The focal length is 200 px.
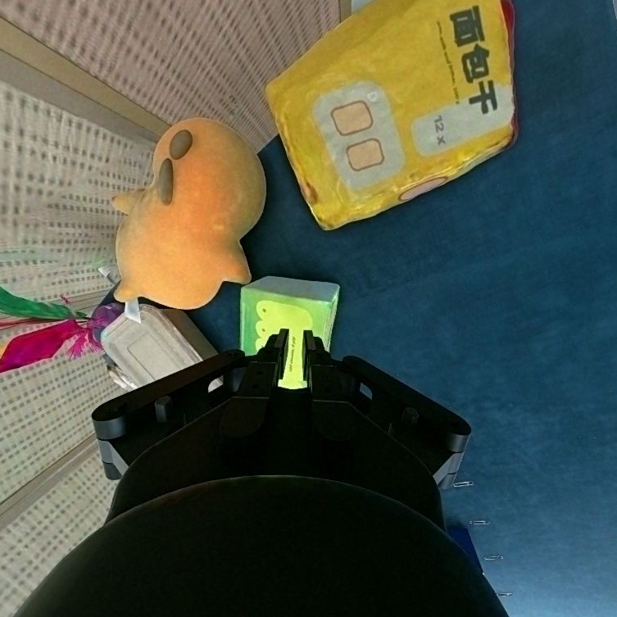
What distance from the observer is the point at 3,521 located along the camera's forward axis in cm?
48.3

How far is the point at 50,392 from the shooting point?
1.710 ft

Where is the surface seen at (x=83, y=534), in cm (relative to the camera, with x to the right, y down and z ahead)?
(-68.2, 68.6, 59.1)

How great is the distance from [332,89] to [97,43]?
37.7cm

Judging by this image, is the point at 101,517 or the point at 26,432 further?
the point at 101,517

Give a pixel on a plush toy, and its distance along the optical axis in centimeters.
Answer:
(179, 242), 18.5 centimeters

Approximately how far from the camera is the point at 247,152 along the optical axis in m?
0.18

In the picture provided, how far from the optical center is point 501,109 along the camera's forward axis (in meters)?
0.15

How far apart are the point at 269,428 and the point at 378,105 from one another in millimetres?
226

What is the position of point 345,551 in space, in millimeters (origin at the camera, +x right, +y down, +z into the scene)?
(4, 25, 20)

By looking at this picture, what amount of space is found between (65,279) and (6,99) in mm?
335

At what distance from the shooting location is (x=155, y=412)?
2.80 inches

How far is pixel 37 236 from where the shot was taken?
366mm

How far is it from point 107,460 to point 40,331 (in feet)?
1.08

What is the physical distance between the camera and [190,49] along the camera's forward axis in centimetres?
34.5

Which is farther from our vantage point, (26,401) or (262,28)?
(26,401)

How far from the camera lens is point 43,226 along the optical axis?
14.32 inches

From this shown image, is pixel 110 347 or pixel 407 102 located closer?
pixel 407 102

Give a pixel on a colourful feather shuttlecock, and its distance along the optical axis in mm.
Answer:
(18, 351), 230 mm
